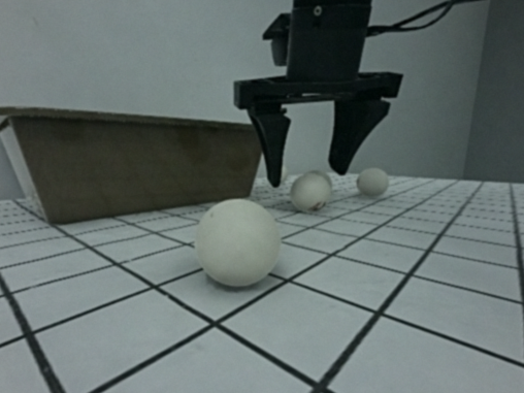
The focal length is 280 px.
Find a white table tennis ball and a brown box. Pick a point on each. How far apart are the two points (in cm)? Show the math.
White table tennis ball: at (375, 186), depth ≈ 36.2 cm
Brown box: at (225, 157), depth ≈ 32.6 cm
Offset in the image plane ≈ 19.7 cm
Depth offset = 36.2 - 32.6 = 3.6 cm
Distance = sqrt(offset in the image plane^2 + depth offset^2) = sqrt(19.7^2 + 3.6^2) = 20.0 cm
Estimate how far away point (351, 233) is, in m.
0.211
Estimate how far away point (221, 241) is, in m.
0.111
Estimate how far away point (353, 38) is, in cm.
19.7
